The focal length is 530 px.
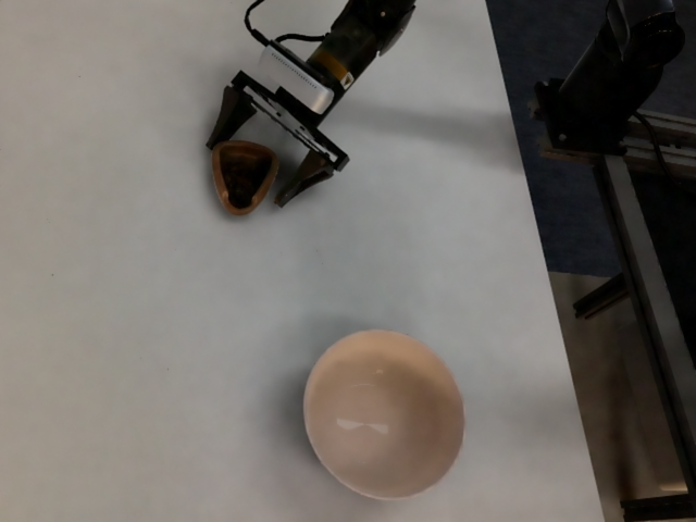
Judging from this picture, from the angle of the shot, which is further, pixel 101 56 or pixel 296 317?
pixel 101 56

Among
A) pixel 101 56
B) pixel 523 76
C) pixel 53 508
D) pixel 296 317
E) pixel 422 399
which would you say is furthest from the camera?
pixel 523 76

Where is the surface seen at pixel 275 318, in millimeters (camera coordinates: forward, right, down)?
(549, -75, 59)

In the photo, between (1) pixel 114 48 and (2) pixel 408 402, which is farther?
(1) pixel 114 48

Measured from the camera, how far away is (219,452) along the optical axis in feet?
1.558

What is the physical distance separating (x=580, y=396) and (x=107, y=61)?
0.885 m

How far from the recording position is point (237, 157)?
0.625 m

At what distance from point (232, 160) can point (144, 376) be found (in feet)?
0.879

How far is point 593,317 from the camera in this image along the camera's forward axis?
3.201 feet

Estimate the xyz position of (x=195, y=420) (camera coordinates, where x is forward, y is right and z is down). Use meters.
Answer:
(0.483, -0.140, 0.146)

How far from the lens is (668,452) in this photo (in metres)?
0.845

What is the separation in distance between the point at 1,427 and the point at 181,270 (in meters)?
0.205

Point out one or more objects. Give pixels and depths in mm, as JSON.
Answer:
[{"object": "beige bowl", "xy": [382, 409], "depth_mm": 526}, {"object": "brown bowl", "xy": [245, 153], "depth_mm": 625}]

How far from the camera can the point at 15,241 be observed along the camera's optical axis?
0.520 meters

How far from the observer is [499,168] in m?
0.733

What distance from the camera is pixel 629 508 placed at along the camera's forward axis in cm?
82.2

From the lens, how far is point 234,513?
45.5 centimetres

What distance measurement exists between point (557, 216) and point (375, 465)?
147.7 cm
